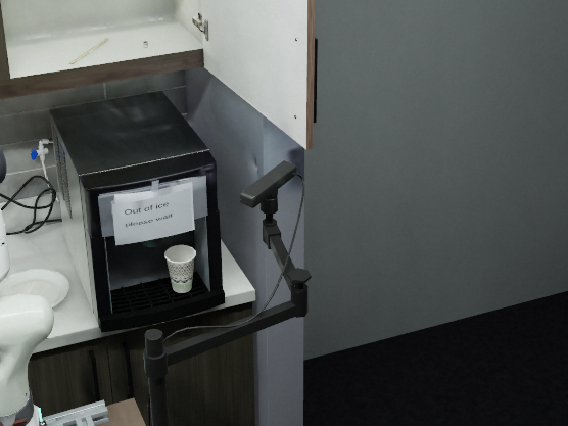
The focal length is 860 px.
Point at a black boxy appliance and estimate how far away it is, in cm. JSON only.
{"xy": [141, 149], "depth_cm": 237.9}
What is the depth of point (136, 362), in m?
2.49
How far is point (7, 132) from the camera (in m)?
2.75
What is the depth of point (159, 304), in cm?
244.5
